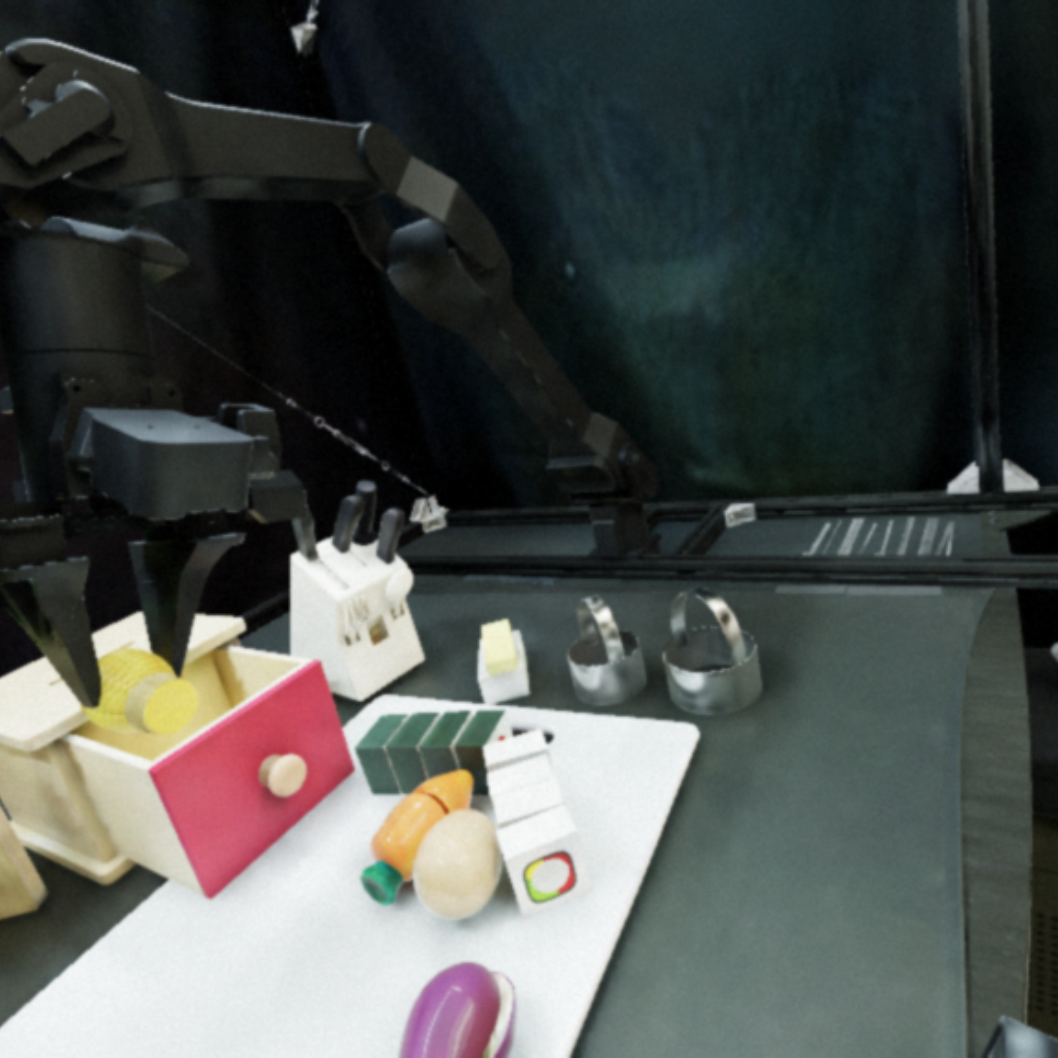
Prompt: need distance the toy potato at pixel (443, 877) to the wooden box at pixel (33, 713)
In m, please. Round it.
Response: 0.30 metres

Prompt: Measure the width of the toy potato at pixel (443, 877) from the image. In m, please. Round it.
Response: 0.04 metres

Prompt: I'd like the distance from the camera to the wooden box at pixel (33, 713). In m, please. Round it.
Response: 0.42 metres

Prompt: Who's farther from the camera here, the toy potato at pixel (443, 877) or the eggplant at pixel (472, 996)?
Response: the toy potato

